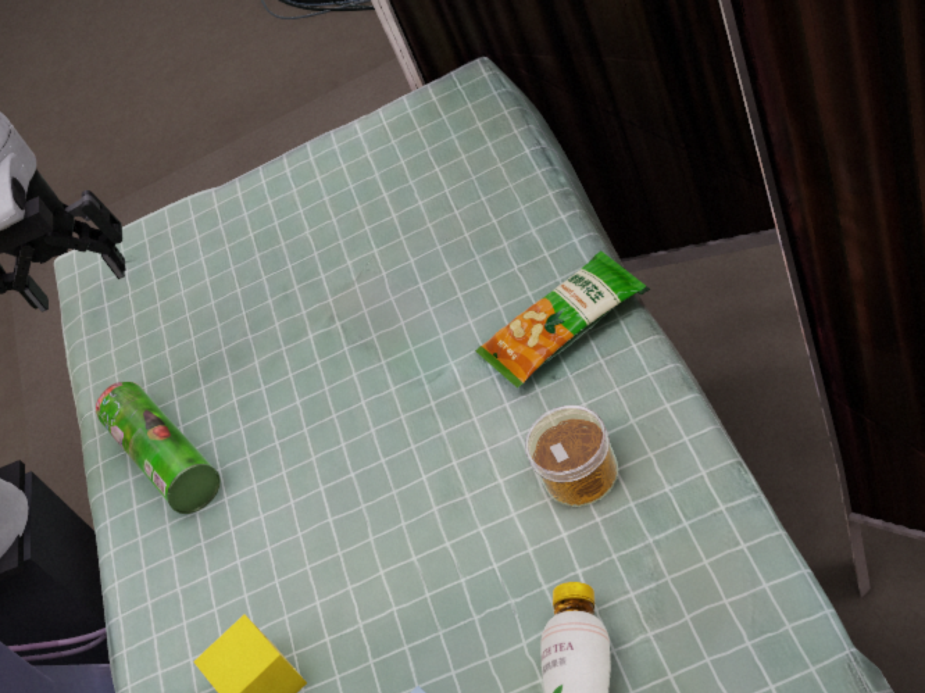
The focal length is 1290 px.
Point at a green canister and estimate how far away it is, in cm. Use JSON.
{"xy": [185, 467], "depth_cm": 149.5}
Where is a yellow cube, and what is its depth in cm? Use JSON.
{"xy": [239, 663], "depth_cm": 130.2}
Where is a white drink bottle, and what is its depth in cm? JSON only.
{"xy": [563, 656], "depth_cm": 118.7}
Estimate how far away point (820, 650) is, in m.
1.167
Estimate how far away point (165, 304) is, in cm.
178.1
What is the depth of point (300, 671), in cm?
135.4
